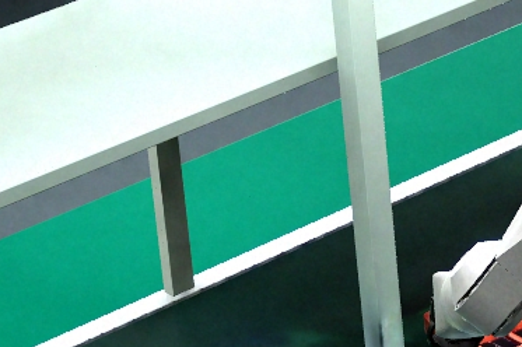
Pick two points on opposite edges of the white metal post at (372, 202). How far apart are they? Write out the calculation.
Real span ≈ 6.1 cm
Endpoints: (351, 205), (391, 201)
Apparent span = √((391 - 351)² + (205 - 201)²) = 40 px
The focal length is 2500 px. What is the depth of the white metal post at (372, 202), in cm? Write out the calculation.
Depth = focal length × real span / apparent span = 2500 × 6.1 / 40 = 381.2 cm
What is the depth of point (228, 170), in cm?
469.7
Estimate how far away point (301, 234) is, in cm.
442.2
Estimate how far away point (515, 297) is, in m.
3.162
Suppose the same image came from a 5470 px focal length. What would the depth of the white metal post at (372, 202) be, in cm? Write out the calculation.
Depth = focal length × real span / apparent span = 5470 × 6.1 / 40 = 834.2 cm
